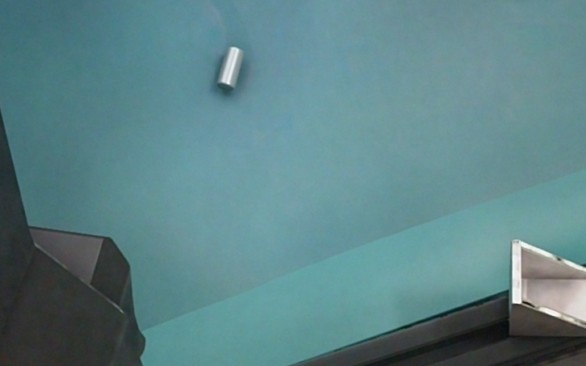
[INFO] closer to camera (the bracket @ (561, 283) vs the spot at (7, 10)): the bracket @ (561, 283)
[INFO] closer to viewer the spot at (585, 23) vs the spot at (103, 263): the spot at (103, 263)
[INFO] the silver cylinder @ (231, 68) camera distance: 53.2 cm
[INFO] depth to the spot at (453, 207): 51.3 cm
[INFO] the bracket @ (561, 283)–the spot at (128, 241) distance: 13.9 cm
